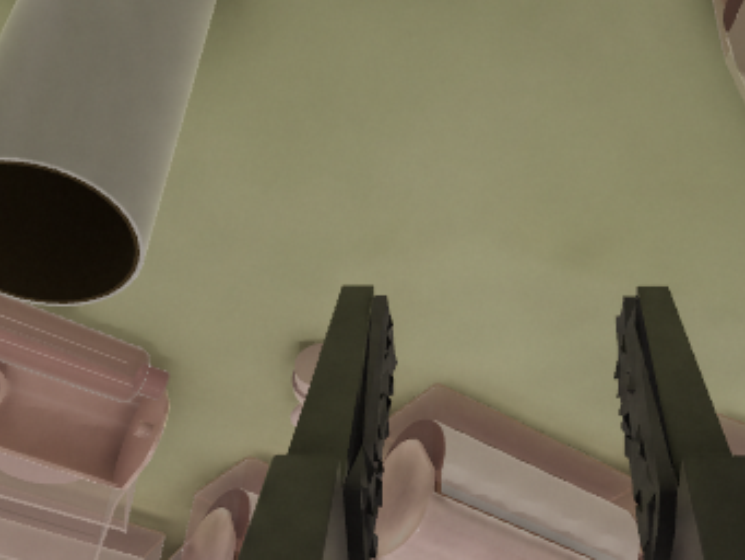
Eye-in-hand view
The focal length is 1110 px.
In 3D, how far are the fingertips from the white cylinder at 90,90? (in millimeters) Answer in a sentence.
From the end effector fingertips to the white cylinder at 90,90 it is 104 mm.
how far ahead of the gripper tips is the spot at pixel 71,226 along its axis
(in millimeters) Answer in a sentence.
The axial distance from the jaws to the spot at pixel 71,226 is 76 mm.
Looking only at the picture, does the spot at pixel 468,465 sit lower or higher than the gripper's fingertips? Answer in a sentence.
The spot at pixel 468,465 is lower in the picture.
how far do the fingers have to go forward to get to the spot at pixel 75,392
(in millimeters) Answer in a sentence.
The gripper's remaining advance to be level with the spot at pixel 75,392 is 188 mm.
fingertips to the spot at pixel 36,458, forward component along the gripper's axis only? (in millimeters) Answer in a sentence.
Projected onto the approach axis, the distance from the fingertips to the spot at pixel 36,458 comes to 158 mm.
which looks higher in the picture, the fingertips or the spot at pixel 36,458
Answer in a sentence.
The fingertips are higher in the picture.
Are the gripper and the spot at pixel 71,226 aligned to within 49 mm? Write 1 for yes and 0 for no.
0
